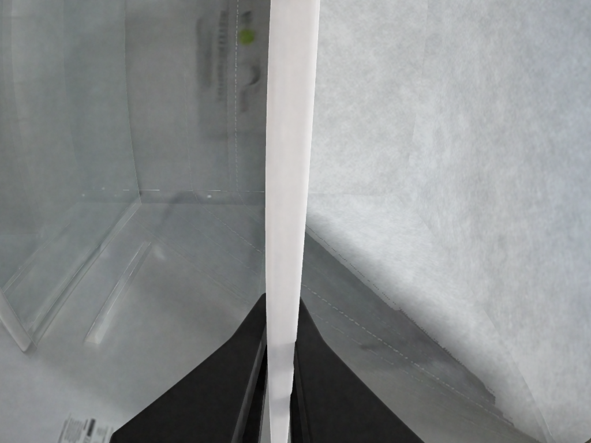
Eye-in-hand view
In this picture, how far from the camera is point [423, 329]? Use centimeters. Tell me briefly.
The camera sees point [423, 329] at a depth of 25.7 centimeters.

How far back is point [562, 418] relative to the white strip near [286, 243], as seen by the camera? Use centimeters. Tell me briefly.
The range offset of point [562, 418] beyond the white strip near [286, 243] is 7.6 centimeters.

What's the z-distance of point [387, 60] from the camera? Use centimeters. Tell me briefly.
Point [387, 60] lies at roughly 37.4 centimeters from the camera.

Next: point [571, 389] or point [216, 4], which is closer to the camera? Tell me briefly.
Between point [571, 389] and point [216, 4], the one closer to the camera is point [571, 389].

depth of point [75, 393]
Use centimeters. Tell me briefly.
From the lens, point [75, 393] is about 16.8 centimeters away.

